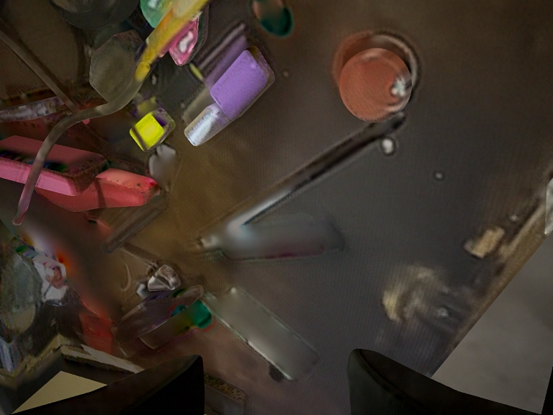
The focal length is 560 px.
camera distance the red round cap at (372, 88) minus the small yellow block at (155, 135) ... -8cm.
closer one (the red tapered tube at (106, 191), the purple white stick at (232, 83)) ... The purple white stick.
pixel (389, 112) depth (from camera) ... 24cm.
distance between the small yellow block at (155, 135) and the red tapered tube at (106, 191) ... 6cm.
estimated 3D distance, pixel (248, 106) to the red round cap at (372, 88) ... 7cm.
